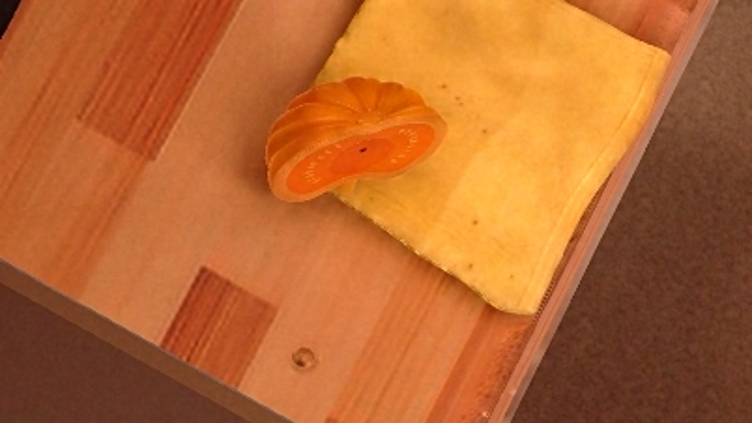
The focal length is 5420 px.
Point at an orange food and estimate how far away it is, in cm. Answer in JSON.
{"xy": [303, 161], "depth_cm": 176.3}
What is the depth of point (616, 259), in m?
2.39
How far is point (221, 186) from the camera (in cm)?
179.8
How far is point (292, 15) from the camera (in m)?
1.82
